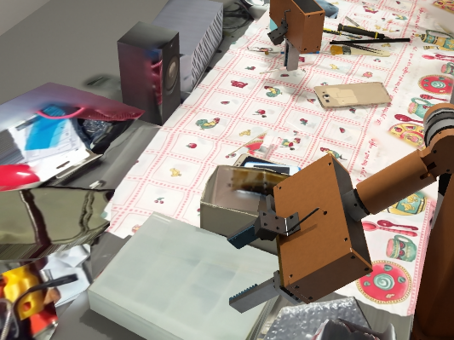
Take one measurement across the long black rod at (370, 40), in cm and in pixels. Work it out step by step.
Physical span ~ 16.9 cm
Opposite edges: (344, 42), (410, 39)
Apparent span = sqrt((410 - 344)**2 + (42 - 39)**2) = 66 px
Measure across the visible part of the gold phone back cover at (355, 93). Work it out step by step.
Physical span ~ 15.5 cm
Opposite edges: (318, 96), (387, 91)
Apparent span = sqrt((387 - 318)**2 + (96 - 91)**2) = 69 px
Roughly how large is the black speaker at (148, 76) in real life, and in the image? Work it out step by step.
Physical span ~ 19.1 cm
Opposite edges: (147, 24), (150, 122)
Apparent span = sqrt((150 - 147)**2 + (122 - 24)**2) = 98 px
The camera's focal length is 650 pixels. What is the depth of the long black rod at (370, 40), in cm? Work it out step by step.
Depth = focal length * physical span / apparent span = 650 * 16.9 / 66 = 166.4 cm
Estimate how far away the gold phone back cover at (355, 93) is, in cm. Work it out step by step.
Depth = focal length * physical span / apparent span = 650 * 15.5 / 69 = 146.0 cm
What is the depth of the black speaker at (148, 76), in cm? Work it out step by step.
Depth = focal length * physical span / apparent span = 650 * 19.1 / 98 = 126.7 cm
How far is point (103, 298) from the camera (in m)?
0.921
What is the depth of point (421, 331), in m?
1.528
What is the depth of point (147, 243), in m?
0.998
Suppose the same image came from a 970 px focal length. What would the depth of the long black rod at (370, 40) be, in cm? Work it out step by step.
Depth = focal length * physical span / apparent span = 970 * 16.9 / 66 = 248.4 cm
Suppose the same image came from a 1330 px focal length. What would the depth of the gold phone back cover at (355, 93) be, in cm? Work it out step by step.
Depth = focal length * physical span / apparent span = 1330 * 15.5 / 69 = 298.8 cm
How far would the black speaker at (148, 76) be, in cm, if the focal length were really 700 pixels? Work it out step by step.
Depth = focal length * physical span / apparent span = 700 * 19.1 / 98 = 136.4 cm
